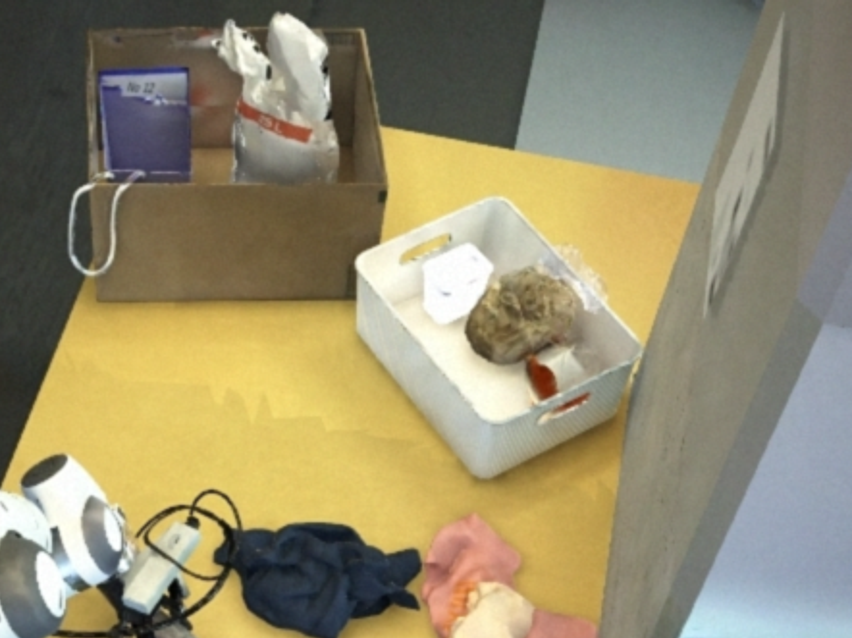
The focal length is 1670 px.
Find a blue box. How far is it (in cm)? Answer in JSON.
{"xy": [143, 137], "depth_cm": 278.1}
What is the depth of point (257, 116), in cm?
264.5
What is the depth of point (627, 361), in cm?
247.8
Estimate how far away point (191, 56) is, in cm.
278.7
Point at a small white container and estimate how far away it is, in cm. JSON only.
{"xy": [446, 303], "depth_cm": 266.9}
